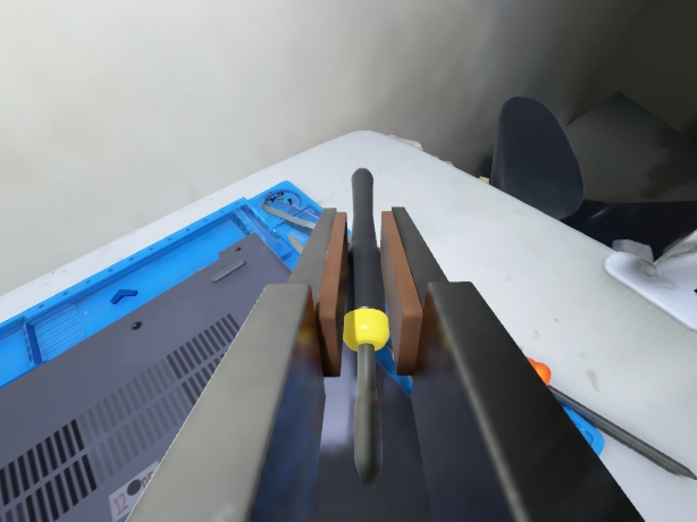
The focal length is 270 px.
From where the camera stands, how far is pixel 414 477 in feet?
0.385

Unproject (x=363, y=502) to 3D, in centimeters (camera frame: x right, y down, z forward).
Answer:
(0.7, 10.8, 11.3)

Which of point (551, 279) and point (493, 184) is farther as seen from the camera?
point (493, 184)

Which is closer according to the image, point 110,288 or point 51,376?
point 51,376

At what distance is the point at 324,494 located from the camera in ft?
0.380

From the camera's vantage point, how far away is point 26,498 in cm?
12.2

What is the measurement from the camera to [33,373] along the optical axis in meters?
0.159

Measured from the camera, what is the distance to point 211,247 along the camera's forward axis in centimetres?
23.6

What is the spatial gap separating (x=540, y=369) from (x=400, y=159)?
0.784 ft

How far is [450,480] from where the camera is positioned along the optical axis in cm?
2.6

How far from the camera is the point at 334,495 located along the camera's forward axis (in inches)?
4.55

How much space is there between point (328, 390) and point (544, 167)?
1.125 ft

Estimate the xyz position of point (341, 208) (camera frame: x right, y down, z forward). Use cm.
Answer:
(-0.6, -4.8, 26.2)

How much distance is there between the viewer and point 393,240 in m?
0.062

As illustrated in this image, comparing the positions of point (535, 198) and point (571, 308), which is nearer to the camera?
point (571, 308)

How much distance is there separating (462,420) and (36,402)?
0.740 feet
